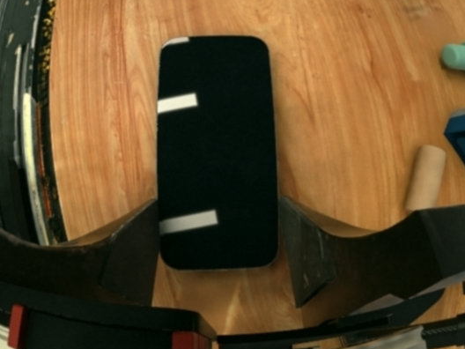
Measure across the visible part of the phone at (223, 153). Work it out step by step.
Actual size ~ 7.0 cm
Endpoints: (155, 153), (277, 153)
Size in the image = 277 - 155 = 122 px
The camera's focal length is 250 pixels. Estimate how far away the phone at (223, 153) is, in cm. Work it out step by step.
Distance from the camera = focal length * actual size / size in the image = 250 * 7.0 / 122 = 14.3 cm
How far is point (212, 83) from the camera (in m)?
0.141
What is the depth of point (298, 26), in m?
0.153
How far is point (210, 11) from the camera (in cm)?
15.3
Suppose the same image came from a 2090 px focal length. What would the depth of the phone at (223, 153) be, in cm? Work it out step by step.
Distance from the camera = focal length * actual size / size in the image = 2090 * 7.0 / 122 = 119.9 cm
